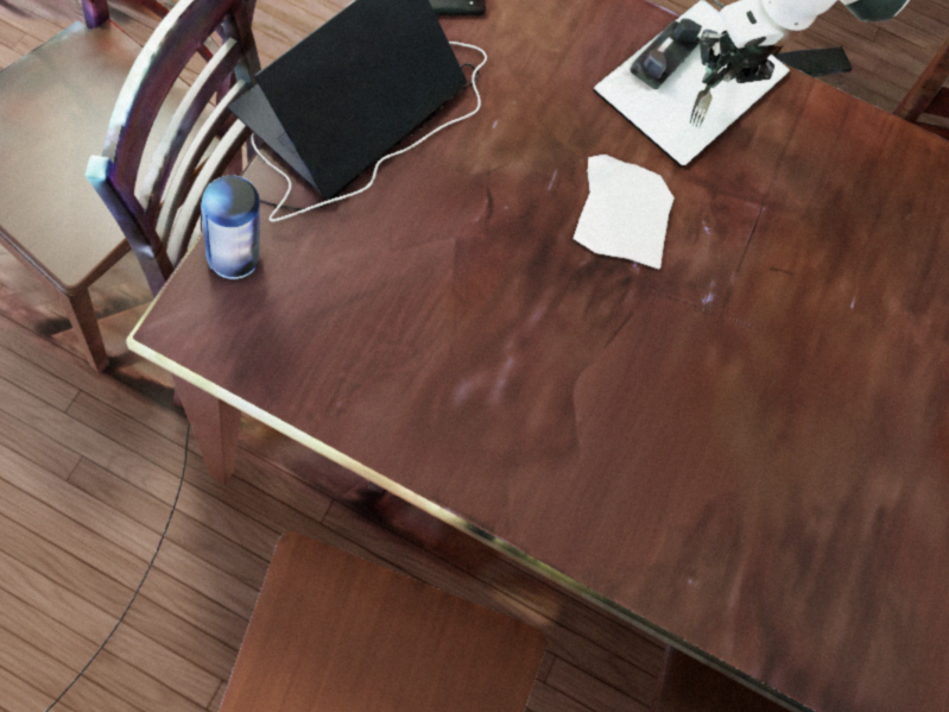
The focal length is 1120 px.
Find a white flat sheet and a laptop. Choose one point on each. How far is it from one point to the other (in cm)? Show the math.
White flat sheet: at (621, 230), depth: about 175.8 cm
Laptop: at (352, 117), depth: about 171.8 cm
Gap across the image: about 45.7 cm
Depth gap = 175.8 - 171.8 = 4.0 cm
Straight-line distance = sqrt(gap across the image^2 + depth gap^2) = sqrt(45.7^2 + 4.0^2) = 45.9 cm
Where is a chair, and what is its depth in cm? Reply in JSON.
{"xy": [61, 108], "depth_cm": 211.9}
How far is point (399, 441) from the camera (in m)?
1.568
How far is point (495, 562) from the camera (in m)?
2.257
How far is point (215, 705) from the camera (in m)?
2.082
